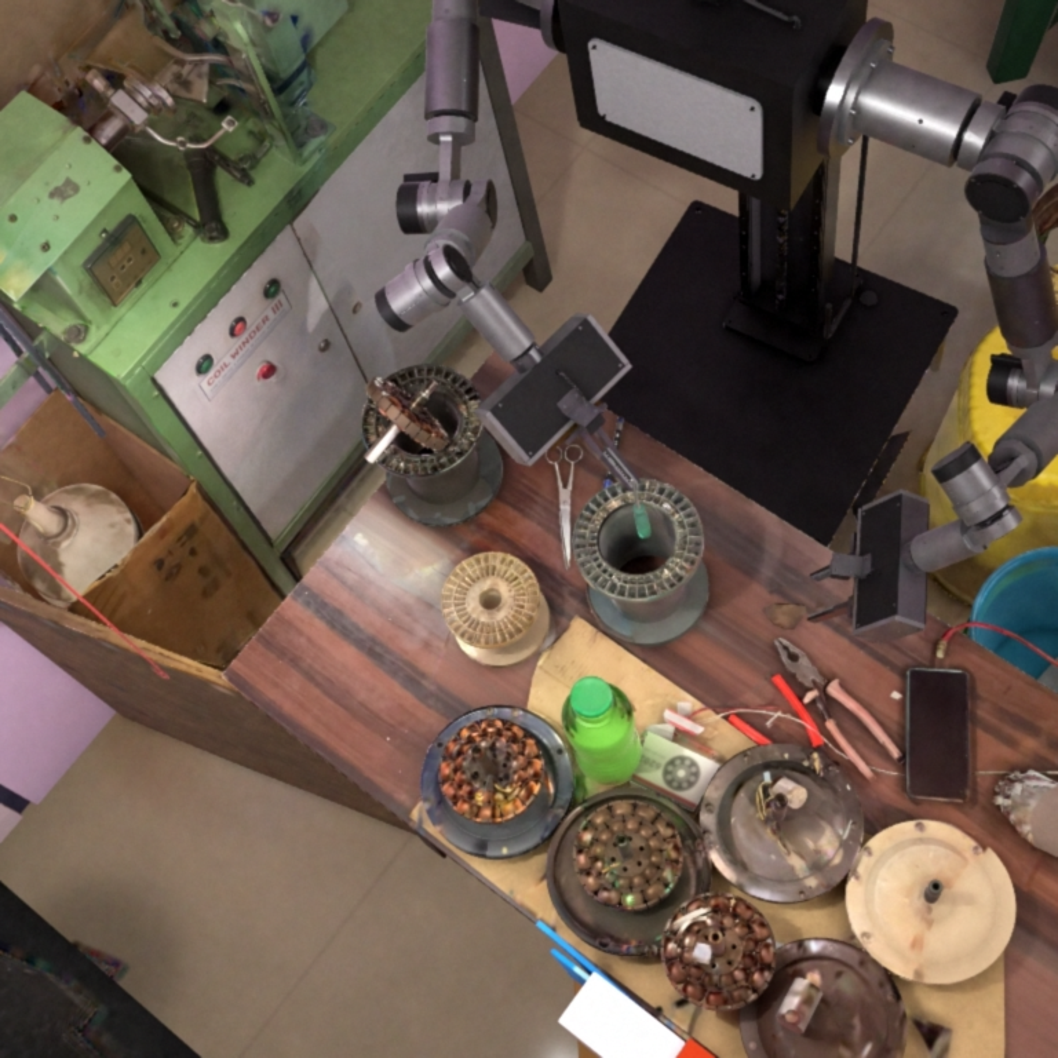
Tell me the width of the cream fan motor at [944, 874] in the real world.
0.19 m.
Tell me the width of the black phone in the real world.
0.07 m.
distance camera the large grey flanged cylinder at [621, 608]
2.06 m.
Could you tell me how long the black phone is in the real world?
0.16 m.
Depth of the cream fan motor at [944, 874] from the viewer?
1.87 m.
